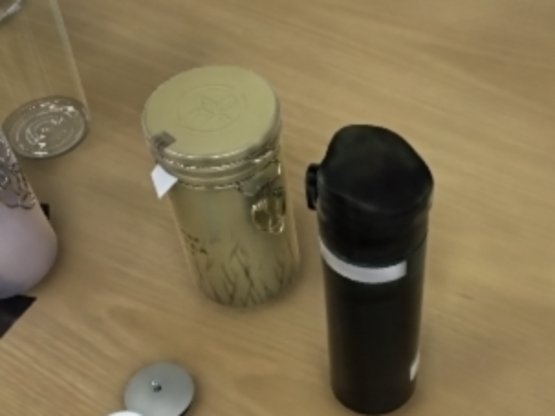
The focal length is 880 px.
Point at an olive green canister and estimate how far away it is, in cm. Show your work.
Location: (257, 253)
Opposite edges: (205, 66), (235, 307)
Size in the image = √((235 - 205)² + (307 - 66)²) = 243 px
Real size ≈ 18.6 cm
Distance = focal length × real size / size in the image = 880 × 18.6 / 243 = 67.4 cm
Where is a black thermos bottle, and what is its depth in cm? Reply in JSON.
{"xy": [381, 294], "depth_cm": 51.4}
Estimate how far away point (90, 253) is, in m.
0.736
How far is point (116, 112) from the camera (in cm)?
84.1
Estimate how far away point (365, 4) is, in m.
0.926
